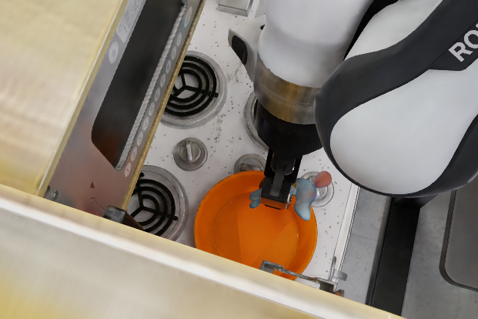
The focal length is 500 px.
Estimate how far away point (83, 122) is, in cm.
35.6
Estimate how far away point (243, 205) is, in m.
0.696
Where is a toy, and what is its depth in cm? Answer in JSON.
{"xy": [301, 188], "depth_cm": 57.6}
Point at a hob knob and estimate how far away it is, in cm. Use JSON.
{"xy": [190, 151], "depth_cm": 73.4}
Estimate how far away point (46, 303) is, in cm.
26.5
